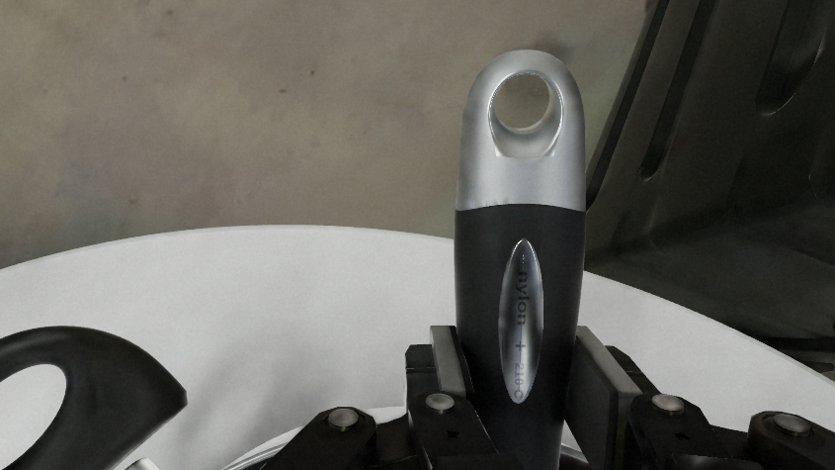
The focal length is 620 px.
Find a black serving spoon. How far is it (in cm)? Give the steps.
Location: (531, 281)
Edge pixels: (454, 278), (582, 278)
Size in the image = 582 - 454 = 128 px
Actual size ≈ 2.8 cm
Distance = focal length · actual size / size in the image = 620 · 2.8 / 128 = 13.6 cm
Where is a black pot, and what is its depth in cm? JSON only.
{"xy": [121, 421], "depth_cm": 18.1}
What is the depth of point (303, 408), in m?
0.28
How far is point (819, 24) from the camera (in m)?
0.46
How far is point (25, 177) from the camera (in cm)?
109.2
